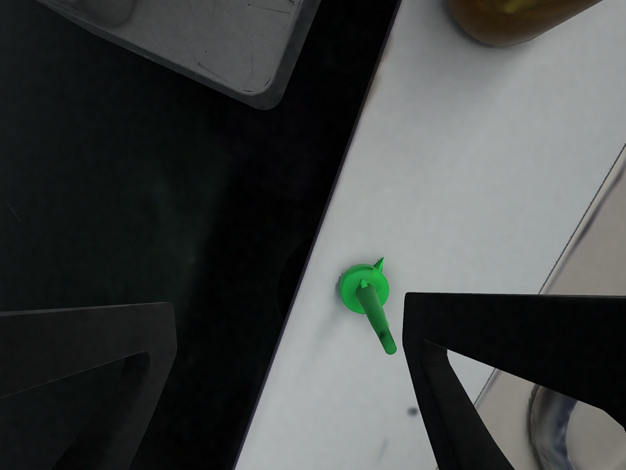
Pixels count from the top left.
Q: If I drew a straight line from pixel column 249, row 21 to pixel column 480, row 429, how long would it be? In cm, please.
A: Approx. 71.4 cm
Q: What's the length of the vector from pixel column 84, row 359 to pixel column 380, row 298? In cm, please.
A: Approx. 15.3 cm
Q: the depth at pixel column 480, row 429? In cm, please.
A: Approx. 6.2 cm
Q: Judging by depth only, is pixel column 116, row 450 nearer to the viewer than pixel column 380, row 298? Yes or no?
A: Yes
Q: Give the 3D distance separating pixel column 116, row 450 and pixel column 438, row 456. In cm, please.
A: Approx. 6.0 cm
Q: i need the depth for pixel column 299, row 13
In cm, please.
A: Approx. 62.1 cm
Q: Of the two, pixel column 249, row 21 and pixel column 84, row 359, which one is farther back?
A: Pixel column 249, row 21
